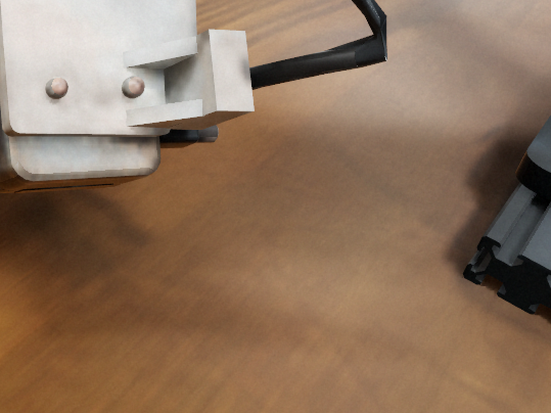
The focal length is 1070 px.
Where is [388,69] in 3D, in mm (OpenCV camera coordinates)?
(53, -64, 506)

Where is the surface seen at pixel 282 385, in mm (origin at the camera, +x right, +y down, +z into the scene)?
(2, 50, 304)

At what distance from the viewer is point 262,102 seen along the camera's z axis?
1.440ft

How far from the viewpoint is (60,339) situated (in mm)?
289

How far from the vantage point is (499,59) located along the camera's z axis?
1.829 feet

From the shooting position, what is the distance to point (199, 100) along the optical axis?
25.1 cm

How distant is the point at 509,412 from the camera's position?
32.7cm

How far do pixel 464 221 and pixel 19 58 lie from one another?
0.707 feet

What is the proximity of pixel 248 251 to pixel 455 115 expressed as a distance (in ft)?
0.563

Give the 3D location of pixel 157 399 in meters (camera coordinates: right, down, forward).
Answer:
(-0.031, 0.051, 0.283)

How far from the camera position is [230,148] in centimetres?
40.1

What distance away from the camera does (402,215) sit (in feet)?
1.314

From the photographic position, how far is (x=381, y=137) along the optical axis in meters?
0.446

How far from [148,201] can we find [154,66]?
0.100 metres

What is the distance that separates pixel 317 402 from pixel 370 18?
116 mm

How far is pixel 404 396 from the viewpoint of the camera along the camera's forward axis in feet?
1.041
